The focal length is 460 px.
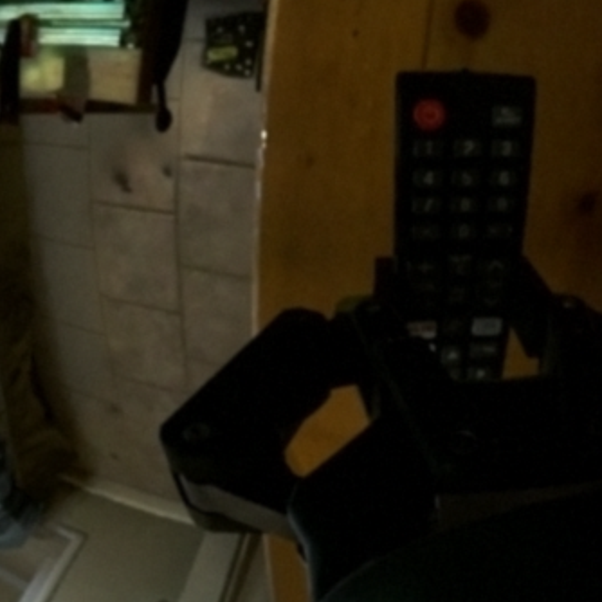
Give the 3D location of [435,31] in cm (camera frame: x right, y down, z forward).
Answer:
(6.5, -13.4, 19.6)

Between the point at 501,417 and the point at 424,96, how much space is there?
8.9 cm

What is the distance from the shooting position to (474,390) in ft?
0.311

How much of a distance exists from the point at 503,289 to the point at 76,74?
1.387ft

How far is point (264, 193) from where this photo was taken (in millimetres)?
252

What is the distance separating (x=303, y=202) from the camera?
25.0 cm

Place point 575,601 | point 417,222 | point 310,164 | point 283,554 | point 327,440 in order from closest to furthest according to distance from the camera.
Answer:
point 575,601, point 417,222, point 310,164, point 327,440, point 283,554

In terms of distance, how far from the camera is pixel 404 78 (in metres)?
0.117

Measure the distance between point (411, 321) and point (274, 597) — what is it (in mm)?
466

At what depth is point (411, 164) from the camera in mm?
130

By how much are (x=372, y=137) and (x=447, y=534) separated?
215 millimetres

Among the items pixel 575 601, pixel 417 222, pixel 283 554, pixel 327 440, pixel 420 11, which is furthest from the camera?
pixel 283 554

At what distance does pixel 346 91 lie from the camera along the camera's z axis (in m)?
0.218

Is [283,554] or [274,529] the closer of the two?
[274,529]

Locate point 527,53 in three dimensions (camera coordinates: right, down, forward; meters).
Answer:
(0.115, -0.125, 0.191)

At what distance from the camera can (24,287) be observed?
4.940 feet

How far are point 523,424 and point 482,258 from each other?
2.84 inches

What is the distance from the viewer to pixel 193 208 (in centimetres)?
124.4

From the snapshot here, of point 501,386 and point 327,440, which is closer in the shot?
point 501,386

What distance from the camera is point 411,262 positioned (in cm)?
14.4

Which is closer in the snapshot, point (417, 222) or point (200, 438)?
point (200, 438)

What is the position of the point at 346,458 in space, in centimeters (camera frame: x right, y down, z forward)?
(0.7, 2.9, 8.2)

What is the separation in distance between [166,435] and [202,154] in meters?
1.180
